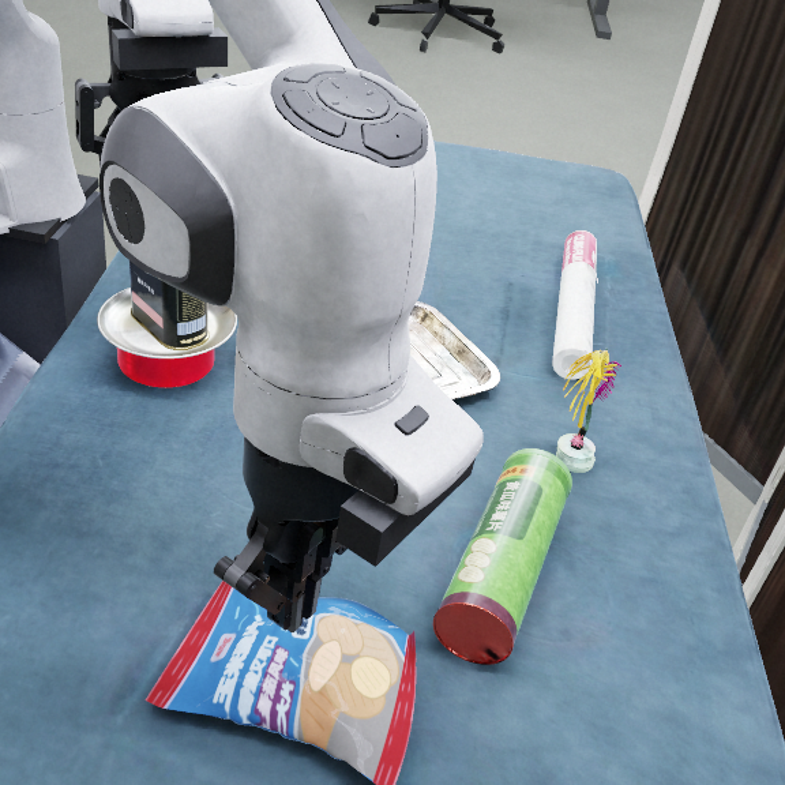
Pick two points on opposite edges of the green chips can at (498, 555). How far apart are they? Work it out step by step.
Physical size: about 6.2 cm
Edges: (468, 545), (539, 570)
Size in pixels = sqrt((539 - 468)^2 + (570 - 545)^2) = 75 px
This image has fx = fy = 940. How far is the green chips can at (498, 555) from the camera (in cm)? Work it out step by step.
Distance = focal length * physical size / size in pixels = 940 * 6.2 / 75 = 77.7 cm
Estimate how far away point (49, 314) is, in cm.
126.3
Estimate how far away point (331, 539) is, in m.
0.565
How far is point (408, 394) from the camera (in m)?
0.476
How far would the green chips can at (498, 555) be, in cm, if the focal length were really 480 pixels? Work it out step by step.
Distance = focal length * physical size / size in pixels = 480 * 6.2 / 75 = 39.7 cm
